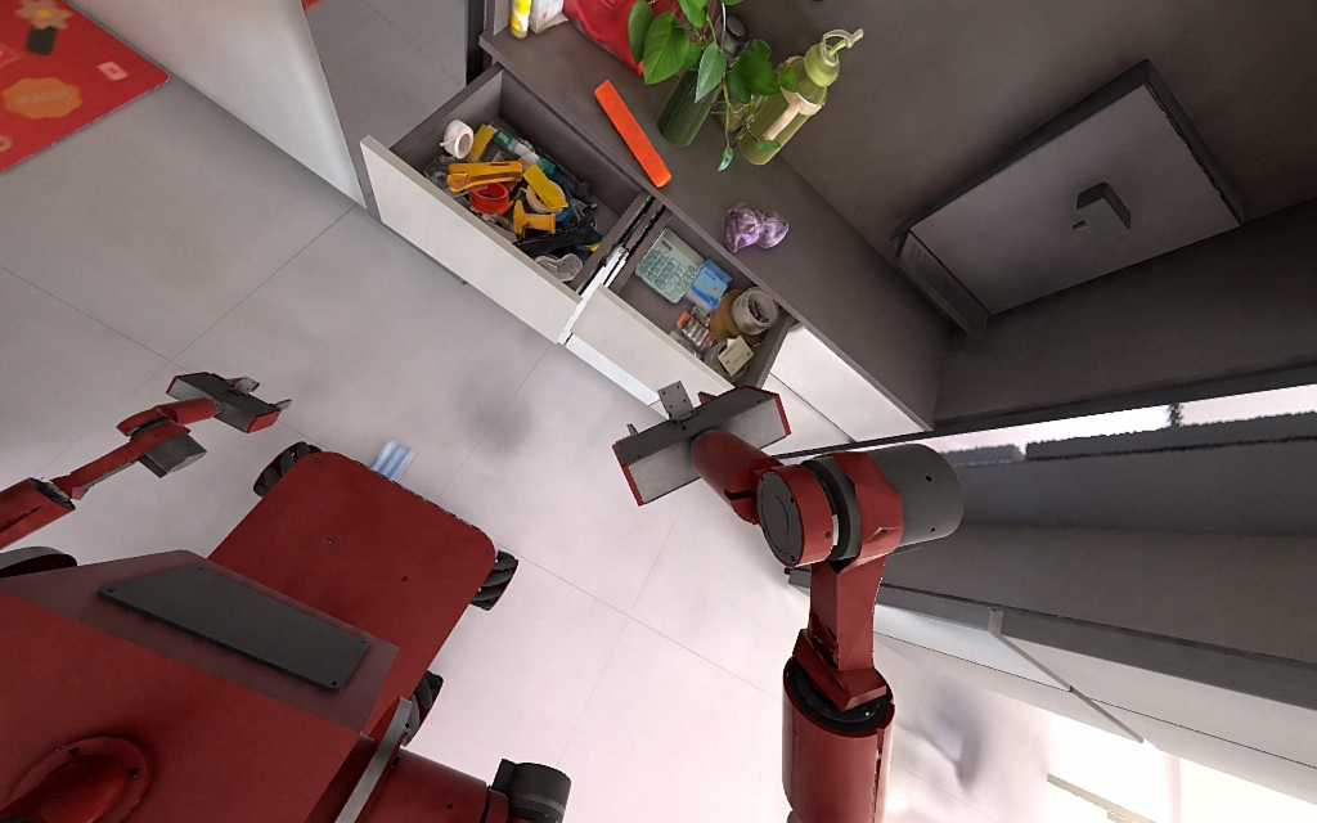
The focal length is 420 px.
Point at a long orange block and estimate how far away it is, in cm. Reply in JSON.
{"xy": [616, 107], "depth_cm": 79.3}
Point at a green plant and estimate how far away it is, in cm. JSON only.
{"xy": [668, 54], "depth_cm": 70.7}
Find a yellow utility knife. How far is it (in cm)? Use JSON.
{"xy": [461, 178], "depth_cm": 75.1}
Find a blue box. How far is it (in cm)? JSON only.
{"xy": [713, 287], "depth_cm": 96.2}
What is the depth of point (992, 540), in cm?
125.0
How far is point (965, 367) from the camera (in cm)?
106.1
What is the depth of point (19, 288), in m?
1.12
